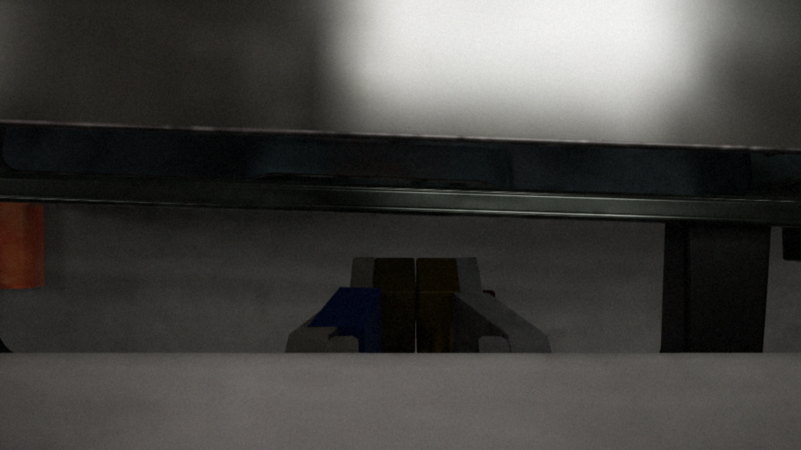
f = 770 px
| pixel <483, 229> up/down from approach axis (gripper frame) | down 8.4 centimetres |
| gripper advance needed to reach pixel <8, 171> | 12.3 centimetres |
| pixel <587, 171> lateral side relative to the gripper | right |
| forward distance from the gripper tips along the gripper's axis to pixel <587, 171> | 10.4 centimetres |
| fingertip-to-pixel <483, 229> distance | 19.7 centimetres |
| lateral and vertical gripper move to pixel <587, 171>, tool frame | right 6.6 centimetres, down 2.0 centimetres |
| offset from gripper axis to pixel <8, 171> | left 16.0 centimetres, down 2.9 centimetres |
